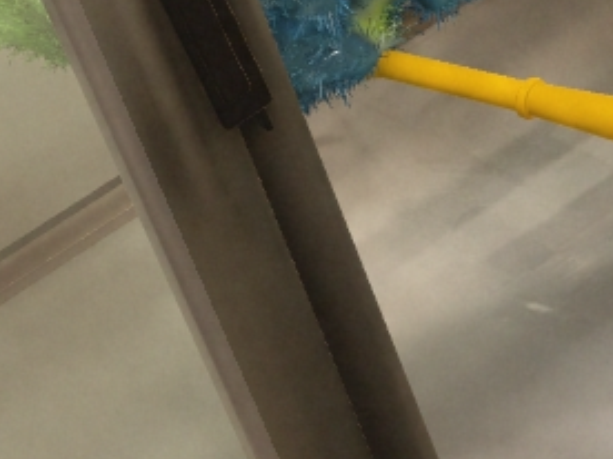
Q1. Estimate how far from the lens the duster at <327, 1> is. Measure in meters.
A1. ~1.09 m.

Q2. Estimate how far from the lens the point at <583, 298> is. Measure in meters.
A2. ~1.50 m.

Q3. Estimate how far from the lens the point at <314, 320> is. Measure in meters.
A3. ~1.13 m.

Q4. Estimate how far from the lens the point at <583, 189> is. Measure in meters.
A4. ~1.58 m.

Q5. Estimate how far from the lens the point at <194, 29> is. Measure in meters.
A5. ~1.03 m.

Q6. Estimate how far from the lens the point at <460, 162> is. Measure in meters.
A6. ~1.65 m.

